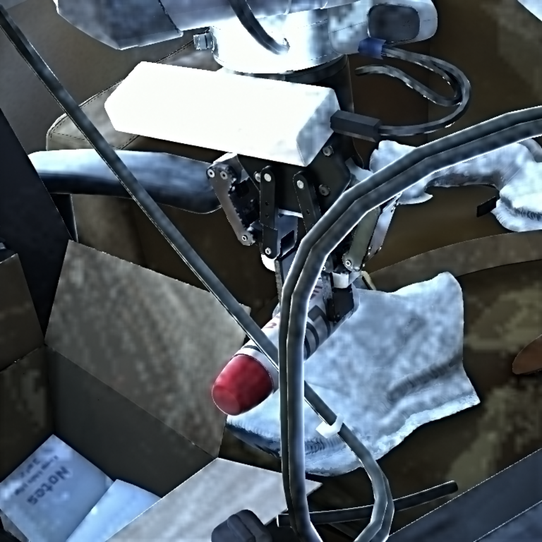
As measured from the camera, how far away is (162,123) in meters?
0.691

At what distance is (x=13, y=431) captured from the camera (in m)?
1.032

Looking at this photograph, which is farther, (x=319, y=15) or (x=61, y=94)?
(x=319, y=15)

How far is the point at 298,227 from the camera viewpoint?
1367 mm

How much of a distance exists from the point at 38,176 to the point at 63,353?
0.495ft

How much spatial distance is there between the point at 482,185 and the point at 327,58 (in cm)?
84.9

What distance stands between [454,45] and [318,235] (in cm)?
121.0

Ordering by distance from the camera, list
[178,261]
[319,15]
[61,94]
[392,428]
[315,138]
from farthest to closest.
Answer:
[178,261] → [392,428] → [319,15] → [315,138] → [61,94]

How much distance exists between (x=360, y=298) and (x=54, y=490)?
0.323 meters

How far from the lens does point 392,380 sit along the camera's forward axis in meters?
1.134

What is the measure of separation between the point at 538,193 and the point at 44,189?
579 mm

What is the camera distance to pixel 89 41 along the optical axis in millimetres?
1355

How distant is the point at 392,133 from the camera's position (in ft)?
2.078

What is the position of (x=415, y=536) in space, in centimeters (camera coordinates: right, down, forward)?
(7.2, 13.2, 62.3)

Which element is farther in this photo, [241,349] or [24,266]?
[24,266]

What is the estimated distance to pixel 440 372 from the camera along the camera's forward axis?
1153 mm

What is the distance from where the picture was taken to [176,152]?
118.2 cm

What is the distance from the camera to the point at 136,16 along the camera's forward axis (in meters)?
0.585

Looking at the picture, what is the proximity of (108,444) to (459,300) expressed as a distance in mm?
348

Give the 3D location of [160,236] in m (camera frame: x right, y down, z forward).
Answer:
(-0.105, -0.032, 1.187)

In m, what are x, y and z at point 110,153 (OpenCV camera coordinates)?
(-0.055, -0.040, 0.428)

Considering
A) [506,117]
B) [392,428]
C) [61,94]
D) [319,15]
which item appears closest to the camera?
[506,117]
